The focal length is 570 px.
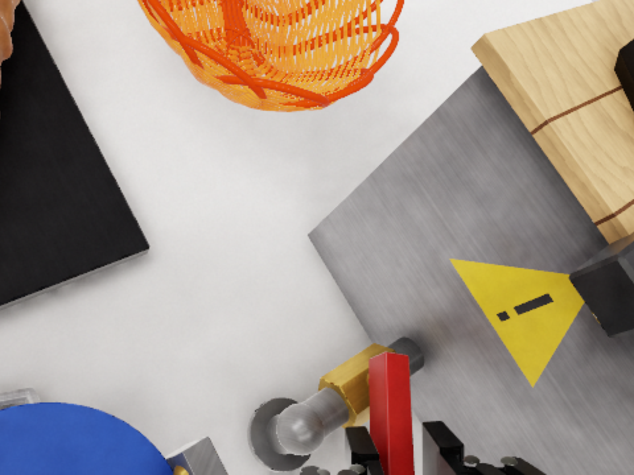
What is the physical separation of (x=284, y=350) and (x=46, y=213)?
0.103m

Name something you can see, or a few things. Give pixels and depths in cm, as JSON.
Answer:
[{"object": "orange basket", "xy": [237, 81], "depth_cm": 21.0}, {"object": "blue container", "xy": [13, 395], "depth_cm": 17.3}]

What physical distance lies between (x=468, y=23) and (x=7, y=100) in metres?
0.281

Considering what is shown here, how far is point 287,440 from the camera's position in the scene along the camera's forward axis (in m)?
0.186

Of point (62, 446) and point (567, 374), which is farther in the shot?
point (567, 374)

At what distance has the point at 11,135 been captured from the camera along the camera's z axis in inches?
8.02

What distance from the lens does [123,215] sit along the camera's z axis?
8.27 inches

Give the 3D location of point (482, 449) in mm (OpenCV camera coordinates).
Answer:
(61, 78, 213)

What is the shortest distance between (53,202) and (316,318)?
0.112 m

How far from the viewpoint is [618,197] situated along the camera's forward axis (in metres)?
0.138

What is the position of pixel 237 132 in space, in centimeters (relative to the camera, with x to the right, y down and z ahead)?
(-3.7, -4.8, 25.7)

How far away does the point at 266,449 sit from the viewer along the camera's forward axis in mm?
202

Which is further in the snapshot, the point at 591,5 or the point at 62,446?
the point at 591,5

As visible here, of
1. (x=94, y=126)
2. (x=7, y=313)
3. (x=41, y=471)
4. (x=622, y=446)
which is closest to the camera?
(x=41, y=471)

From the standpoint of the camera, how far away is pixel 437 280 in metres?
0.198

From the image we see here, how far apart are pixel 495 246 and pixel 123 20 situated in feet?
0.634

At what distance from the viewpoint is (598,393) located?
6.53 inches

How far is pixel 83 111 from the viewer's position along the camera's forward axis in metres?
0.229
